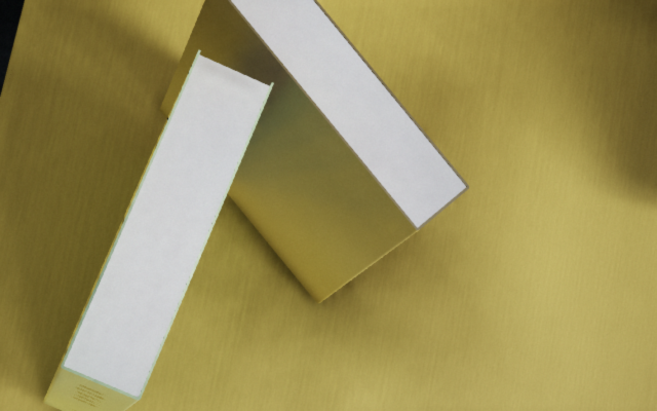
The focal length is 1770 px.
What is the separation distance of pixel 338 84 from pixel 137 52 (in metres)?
0.29

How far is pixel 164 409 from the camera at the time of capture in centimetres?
110.7

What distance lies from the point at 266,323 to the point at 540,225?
19.7 cm

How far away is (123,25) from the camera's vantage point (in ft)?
3.76

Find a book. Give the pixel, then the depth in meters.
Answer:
(126,279), 0.848 meters

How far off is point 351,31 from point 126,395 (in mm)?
413

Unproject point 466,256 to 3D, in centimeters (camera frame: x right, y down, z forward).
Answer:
(9.1, 3.3, 116.4)

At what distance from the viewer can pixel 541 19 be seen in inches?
47.47

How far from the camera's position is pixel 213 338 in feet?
3.68

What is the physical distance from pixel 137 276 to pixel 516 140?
40.9cm

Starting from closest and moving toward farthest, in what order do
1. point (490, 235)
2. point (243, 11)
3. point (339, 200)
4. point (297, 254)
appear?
point (243, 11)
point (339, 200)
point (297, 254)
point (490, 235)

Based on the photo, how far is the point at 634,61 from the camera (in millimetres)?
1214

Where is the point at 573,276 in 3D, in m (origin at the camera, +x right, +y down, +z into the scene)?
(0.163, 0.047, 1.176)

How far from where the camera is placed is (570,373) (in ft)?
3.82

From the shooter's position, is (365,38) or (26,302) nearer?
(26,302)

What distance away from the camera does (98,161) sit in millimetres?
1127

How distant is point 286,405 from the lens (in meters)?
1.12

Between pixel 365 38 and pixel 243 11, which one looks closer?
pixel 243 11
